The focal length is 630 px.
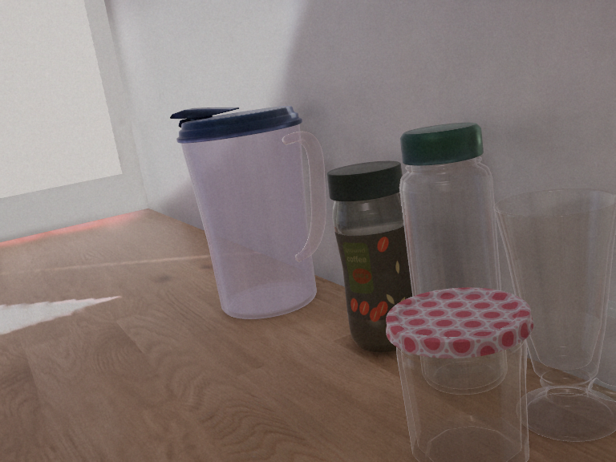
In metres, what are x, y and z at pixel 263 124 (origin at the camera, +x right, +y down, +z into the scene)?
(-0.045, -0.107, 0.630)

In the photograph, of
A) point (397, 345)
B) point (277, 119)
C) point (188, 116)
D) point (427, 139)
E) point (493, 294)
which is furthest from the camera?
point (188, 116)

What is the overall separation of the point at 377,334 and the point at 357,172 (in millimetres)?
143

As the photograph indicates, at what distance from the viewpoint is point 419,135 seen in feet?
1.411

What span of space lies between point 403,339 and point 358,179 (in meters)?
0.191

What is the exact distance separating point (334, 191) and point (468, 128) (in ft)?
0.462

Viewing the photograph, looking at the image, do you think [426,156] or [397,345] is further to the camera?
[426,156]

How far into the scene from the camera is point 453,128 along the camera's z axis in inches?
16.89

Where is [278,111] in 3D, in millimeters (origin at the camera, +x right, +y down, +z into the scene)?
(-30, -124, 647)

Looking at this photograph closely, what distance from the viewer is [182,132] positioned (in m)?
0.655

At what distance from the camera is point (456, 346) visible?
33.7cm

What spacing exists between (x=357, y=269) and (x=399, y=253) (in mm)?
39

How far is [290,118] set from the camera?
65.5 centimetres

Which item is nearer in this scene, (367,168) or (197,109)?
(367,168)

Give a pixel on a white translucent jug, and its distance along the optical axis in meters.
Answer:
(257, 285), 0.671 meters

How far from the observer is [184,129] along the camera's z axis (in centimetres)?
65.7

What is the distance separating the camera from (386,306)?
54.1 centimetres

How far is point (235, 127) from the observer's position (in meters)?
0.623
